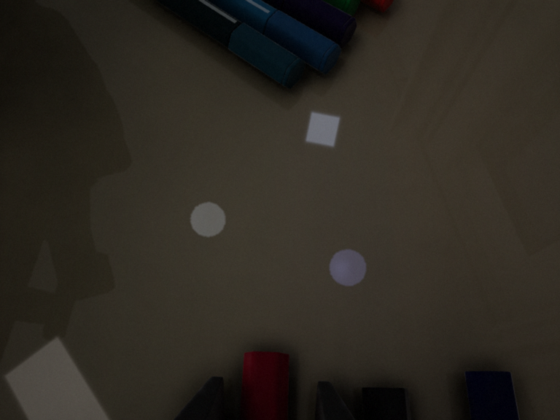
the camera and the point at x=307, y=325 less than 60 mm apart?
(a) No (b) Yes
a
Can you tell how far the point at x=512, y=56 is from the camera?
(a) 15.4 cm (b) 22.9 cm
a
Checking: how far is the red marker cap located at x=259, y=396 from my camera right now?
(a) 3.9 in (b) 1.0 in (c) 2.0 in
a
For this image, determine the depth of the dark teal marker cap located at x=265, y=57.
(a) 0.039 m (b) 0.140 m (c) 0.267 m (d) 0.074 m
b
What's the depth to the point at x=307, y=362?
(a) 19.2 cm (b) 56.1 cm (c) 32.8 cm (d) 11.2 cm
d
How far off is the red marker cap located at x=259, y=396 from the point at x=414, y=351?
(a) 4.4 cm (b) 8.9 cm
a
